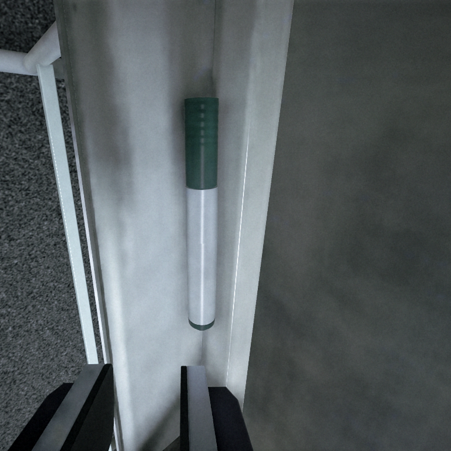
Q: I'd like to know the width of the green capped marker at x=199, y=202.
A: approximately 1.8 cm
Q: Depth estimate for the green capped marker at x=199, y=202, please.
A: approximately 13.8 cm
